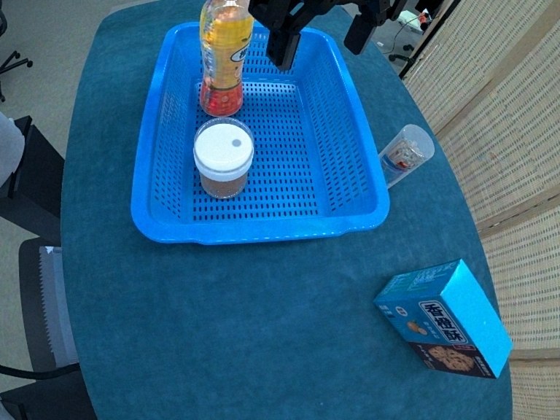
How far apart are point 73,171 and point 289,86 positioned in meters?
0.397

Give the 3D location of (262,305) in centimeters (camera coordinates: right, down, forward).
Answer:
(-2.1, 11.9, 31.4)

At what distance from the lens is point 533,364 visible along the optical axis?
464 millimetres

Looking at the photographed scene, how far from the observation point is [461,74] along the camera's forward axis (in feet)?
2.823

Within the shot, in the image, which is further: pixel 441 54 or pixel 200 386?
pixel 441 54

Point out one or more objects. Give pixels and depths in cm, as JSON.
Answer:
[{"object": "basket", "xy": [365, 208], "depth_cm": 29.0}, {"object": "drink bottle", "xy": [219, 100], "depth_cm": 35.7}, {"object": "blue box", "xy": [459, 332], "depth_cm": 21.7}]

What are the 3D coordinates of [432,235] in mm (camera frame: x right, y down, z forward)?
(260, 44, 399)

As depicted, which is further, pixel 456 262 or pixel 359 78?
pixel 359 78

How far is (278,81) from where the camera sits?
17.48 inches

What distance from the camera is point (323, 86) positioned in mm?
381

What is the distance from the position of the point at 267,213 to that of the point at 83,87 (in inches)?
17.09

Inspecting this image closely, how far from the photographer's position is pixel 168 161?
29.0 cm

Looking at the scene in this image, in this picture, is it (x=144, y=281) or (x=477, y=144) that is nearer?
(x=144, y=281)

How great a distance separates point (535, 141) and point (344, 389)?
95.0cm

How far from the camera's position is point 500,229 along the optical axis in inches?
29.32

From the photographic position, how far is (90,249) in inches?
11.44

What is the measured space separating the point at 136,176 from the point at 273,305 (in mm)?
219

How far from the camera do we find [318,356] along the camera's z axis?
0.303 m
